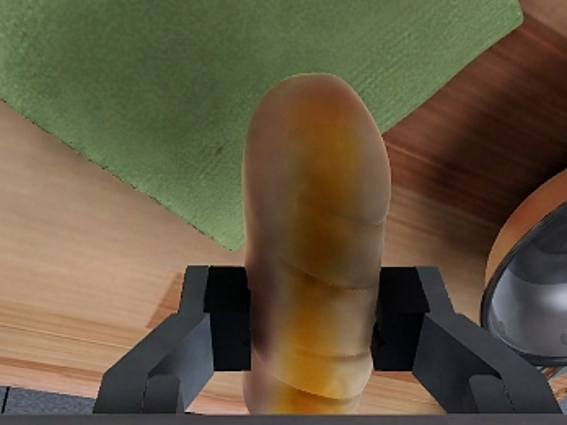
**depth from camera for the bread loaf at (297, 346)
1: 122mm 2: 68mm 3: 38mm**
1

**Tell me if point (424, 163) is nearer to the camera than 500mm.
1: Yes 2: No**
1

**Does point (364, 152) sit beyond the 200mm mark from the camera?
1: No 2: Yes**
1

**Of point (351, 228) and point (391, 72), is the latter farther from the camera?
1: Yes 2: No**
1

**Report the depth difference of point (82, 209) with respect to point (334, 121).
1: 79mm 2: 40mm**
1

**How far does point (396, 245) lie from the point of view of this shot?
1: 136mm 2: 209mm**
2

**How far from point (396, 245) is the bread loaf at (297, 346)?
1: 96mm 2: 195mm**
1

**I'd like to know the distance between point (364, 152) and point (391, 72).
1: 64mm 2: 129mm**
1

